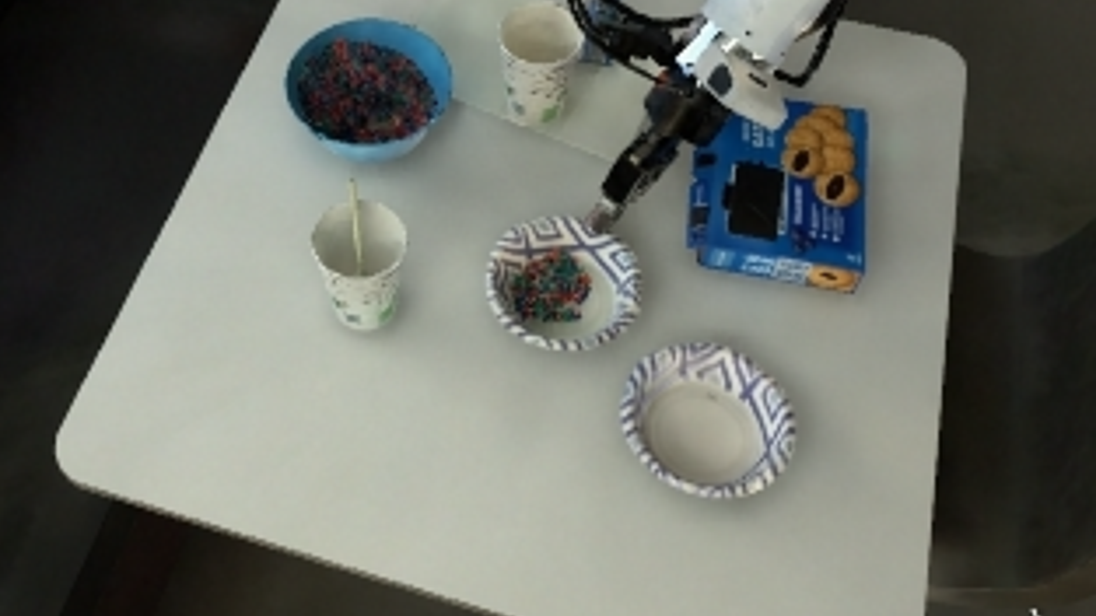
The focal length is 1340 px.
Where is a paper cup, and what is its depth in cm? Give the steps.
Position in the image: (533, 71)
Edge pixels: (540, 4), (540, 125)
Apparent span = 125 - 4 = 121 px
True span ≈ 12.8 cm
Distance from the camera = focal length * true span / apparent span = 1340 * 12.8 / 121 = 141.8 cm
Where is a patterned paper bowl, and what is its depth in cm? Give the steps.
Position in the image: (600, 257)
Edge pixels: (486, 283), (639, 283)
Apparent span = 639 - 486 = 153 px
True span ≈ 14.5 cm
Distance from the camera = focal length * true span / apparent span = 1340 * 14.5 / 153 = 127.0 cm
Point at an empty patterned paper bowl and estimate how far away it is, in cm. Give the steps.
Position in the image: (674, 421)
Edge pixels: (619, 420), (793, 420)
Apparent span = 793 - 619 = 174 px
True span ≈ 15.2 cm
Distance from the camera = focal length * true span / apparent span = 1340 * 15.2 / 174 = 117.1 cm
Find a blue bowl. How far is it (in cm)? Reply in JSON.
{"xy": [372, 29], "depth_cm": 145.1}
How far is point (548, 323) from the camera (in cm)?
128.0
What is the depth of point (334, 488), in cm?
118.6
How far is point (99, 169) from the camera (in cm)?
172.7
